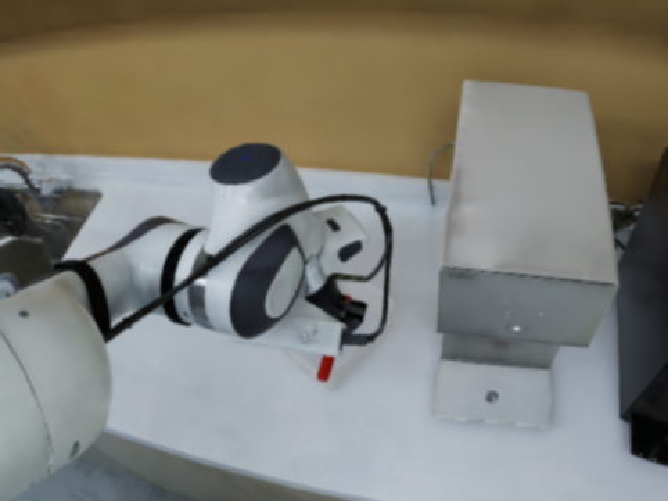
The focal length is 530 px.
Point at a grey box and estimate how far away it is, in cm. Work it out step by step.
Location: (453, 387)
Edges: (435, 387), (551, 399)
Span in the image = √((551 - 435)² + (399 - 387)²) = 117 px
Physical span ≈ 18.4 cm
Depth = focal length × physical span / span in the image = 530 × 18.4 / 117 = 83.4 cm
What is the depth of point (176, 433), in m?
0.805
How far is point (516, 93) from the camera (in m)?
0.672
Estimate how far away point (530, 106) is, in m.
0.653
